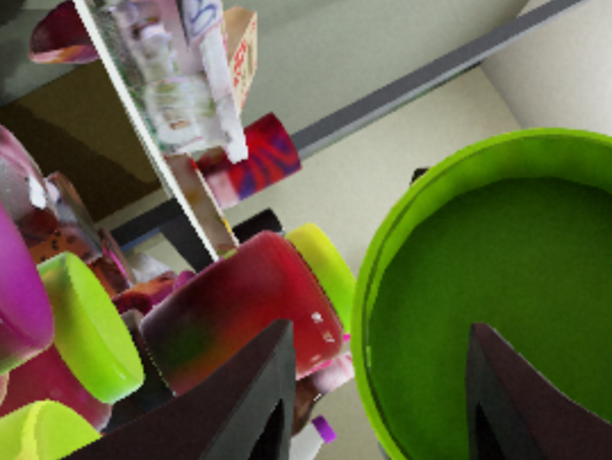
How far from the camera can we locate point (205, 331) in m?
0.42

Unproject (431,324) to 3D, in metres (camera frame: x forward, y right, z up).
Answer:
(0.142, 0.028, -0.022)

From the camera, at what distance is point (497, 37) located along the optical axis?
108.1 cm

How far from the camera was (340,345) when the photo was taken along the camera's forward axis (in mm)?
452

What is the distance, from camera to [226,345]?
0.41 metres

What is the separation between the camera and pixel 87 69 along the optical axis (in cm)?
104.7

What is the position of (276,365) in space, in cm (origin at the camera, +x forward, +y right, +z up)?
(9.8, -0.5, -2.1)

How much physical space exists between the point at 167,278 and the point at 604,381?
58.5 centimetres

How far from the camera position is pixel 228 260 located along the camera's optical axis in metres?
0.44

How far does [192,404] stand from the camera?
77 mm

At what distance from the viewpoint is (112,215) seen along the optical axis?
39.96 inches

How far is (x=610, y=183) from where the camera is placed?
14.2cm

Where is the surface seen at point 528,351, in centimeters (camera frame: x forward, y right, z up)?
(13.7, 4.9, -2.9)
